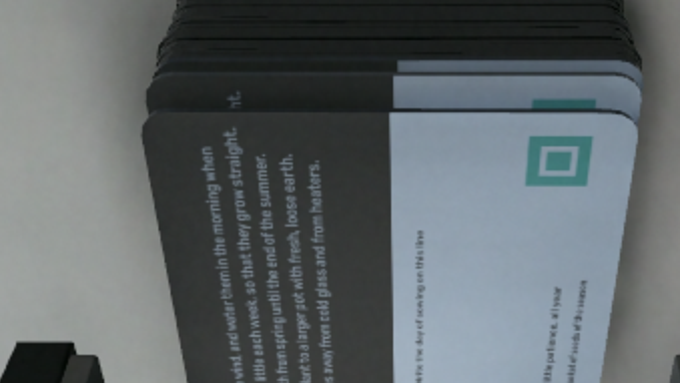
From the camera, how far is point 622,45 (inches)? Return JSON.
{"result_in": 4.7}

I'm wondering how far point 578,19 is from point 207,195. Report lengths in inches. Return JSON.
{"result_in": 1.8}

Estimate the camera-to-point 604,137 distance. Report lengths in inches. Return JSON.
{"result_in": 4.7}

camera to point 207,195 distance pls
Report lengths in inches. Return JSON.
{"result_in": 5.0}

